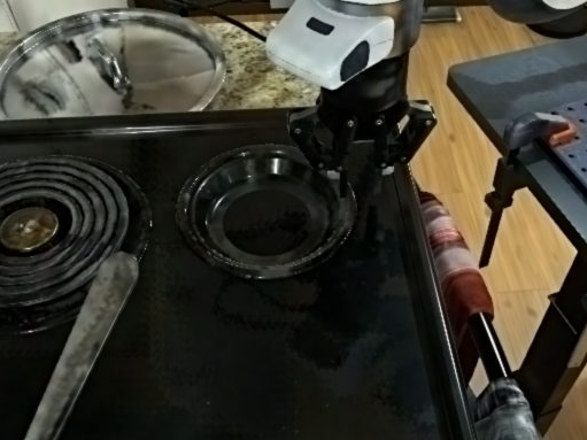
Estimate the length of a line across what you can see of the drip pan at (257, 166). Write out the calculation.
True size ~ 18.4 cm
Edge pixels: (175, 211), (356, 211)
Size in pixels = 356 - 175 = 181 px
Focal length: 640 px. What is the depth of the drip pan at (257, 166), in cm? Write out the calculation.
Distance = focal length * true size / size in pixels = 640 * 18.4 / 181 = 65.1 cm
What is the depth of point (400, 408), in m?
0.530
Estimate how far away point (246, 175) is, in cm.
71.3
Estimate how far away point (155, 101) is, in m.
0.826
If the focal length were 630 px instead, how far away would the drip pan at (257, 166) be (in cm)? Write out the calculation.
Distance = focal length * true size / size in pixels = 630 * 18.4 / 181 = 64.0 cm
